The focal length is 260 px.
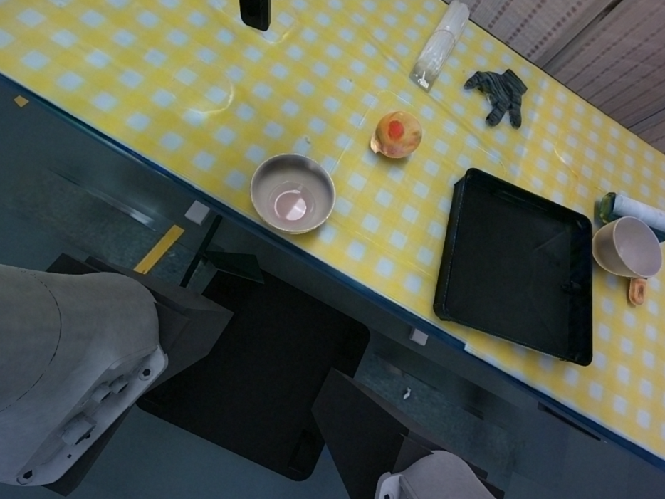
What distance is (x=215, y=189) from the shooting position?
0.392 m

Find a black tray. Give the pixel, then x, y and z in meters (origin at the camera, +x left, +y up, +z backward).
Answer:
(489, 273), at (-0.278, -0.044, -0.467)

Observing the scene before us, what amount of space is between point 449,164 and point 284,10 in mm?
433

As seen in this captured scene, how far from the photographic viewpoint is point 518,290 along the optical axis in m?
0.472

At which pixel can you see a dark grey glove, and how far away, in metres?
[506, 88], 0.577 metres

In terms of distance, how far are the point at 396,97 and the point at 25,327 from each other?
595mm

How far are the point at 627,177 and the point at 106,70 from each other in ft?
3.492

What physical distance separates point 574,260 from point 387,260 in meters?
0.382

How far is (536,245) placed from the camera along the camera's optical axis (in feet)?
1.663

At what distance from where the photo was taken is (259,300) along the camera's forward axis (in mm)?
991

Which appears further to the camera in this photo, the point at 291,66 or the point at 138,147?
the point at 291,66

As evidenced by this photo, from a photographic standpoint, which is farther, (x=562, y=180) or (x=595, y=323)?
(x=562, y=180)

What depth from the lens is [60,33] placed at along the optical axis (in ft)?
1.299

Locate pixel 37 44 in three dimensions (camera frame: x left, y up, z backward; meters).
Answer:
(0.436, 0.301, -0.383)

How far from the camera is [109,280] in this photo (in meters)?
0.289

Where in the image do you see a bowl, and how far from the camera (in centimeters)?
[279, 201], 40.4 centimeters

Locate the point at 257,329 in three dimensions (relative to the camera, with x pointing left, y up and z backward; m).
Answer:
(0.285, -0.304, -0.963)

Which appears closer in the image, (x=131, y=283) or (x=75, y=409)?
(x=75, y=409)

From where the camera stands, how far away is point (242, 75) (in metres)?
0.452

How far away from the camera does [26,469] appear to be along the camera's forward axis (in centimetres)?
22.8
